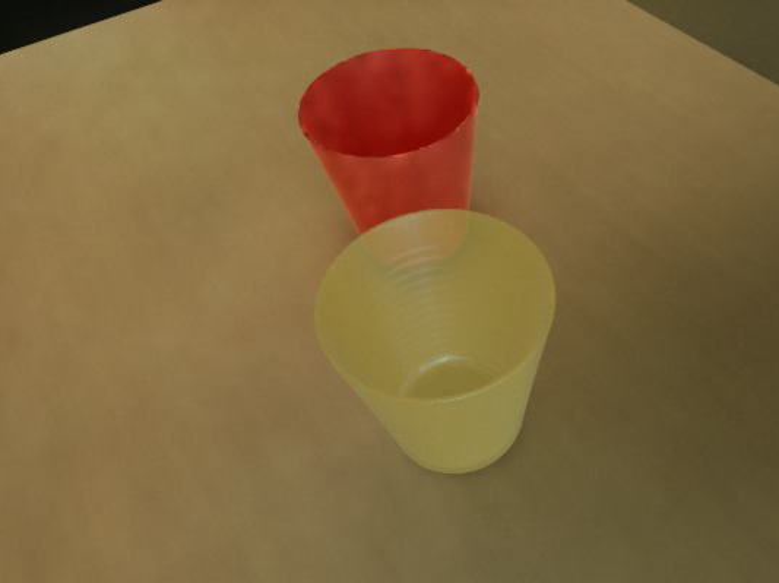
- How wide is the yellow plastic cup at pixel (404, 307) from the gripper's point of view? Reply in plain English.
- It's about 2.9in across.
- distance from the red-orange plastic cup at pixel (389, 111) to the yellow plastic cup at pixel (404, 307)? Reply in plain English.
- approx 4.4in
